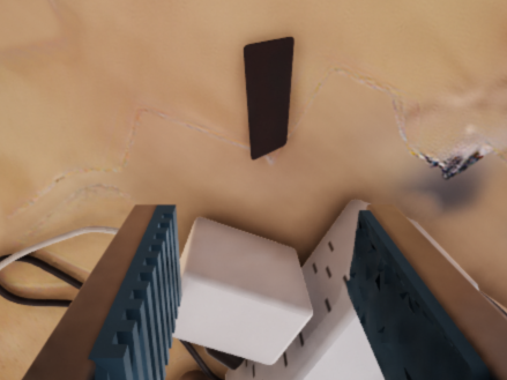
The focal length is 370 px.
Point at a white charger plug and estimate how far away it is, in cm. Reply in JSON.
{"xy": [235, 315], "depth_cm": 13.9}
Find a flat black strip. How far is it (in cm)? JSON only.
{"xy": [262, 127], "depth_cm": 15.8}
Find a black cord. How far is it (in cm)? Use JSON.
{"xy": [53, 302], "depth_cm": 19.0}
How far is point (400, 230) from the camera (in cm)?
6.9
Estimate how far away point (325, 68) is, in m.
0.151
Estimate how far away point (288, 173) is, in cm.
16.8
